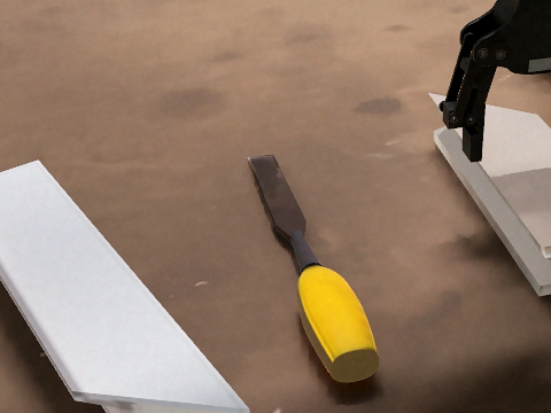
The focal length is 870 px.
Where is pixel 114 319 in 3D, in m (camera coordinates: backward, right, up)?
(-0.434, -0.080, -0.056)

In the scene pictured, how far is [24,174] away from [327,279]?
21.8 centimetres

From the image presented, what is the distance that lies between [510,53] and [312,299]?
0.174 meters

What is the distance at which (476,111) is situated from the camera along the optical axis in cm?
49.4

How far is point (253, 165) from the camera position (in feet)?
2.010

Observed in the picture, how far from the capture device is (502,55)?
18.61 inches

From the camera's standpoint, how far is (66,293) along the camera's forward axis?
17.90 inches

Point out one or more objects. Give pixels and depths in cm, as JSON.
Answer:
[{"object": "yellow handled chisel", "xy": [344, 325], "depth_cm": 43.4}]

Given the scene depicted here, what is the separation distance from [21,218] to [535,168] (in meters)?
0.309

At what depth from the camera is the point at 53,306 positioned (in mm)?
446

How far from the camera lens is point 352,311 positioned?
1.456 feet

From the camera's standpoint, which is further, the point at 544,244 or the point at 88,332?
the point at 544,244

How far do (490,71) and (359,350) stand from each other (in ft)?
0.580

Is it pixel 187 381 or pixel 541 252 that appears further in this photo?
pixel 541 252

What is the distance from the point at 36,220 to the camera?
0.515m

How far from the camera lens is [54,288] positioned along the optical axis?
0.459m

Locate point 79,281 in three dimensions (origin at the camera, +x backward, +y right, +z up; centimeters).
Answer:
(-46.2, -10.3, -4.0)

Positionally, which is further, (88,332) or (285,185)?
(285,185)
